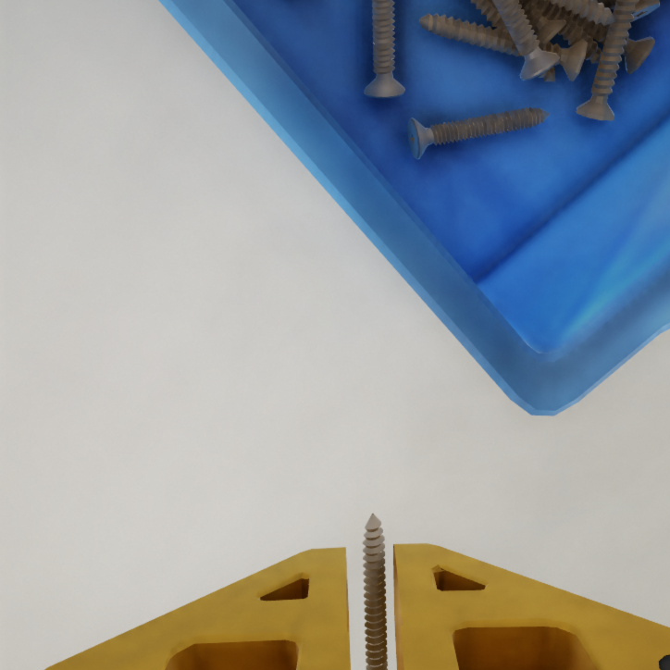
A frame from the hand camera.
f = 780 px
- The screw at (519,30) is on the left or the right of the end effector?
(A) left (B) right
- B
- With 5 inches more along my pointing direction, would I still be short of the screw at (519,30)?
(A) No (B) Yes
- A
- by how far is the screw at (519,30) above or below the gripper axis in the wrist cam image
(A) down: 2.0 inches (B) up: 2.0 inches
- B
